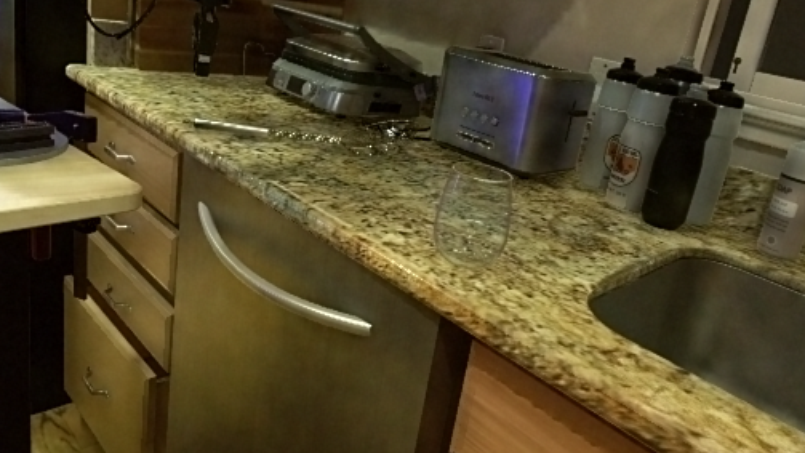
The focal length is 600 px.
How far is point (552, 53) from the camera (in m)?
1.252
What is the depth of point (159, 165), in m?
1.069
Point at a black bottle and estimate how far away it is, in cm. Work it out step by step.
Position in the image: (656, 204)
Opposite edges: (659, 228), (691, 117)
Size in the image = √((691 − 659)² + (228 − 117)²) = 116 px
Physical size ≈ 17.7 cm
Depth = focal length × physical size ÷ size in the image = 600 × 17.7 ÷ 116 = 91.6 cm
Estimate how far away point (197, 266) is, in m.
0.973
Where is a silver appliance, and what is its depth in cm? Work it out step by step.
Position in the image: (306, 71)
Opposite edges: (333, 113), (357, 24)
Size in the image = √((357 − 333)² + (113 − 24)²) = 92 px
Physical size ≈ 18.8 cm
Depth = focal length × physical size ÷ size in the image = 600 × 18.8 ÷ 92 = 122.6 cm
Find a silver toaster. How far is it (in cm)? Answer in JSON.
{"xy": [540, 136], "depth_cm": 102.6}
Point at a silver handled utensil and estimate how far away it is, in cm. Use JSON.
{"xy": [202, 125], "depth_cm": 98.1}
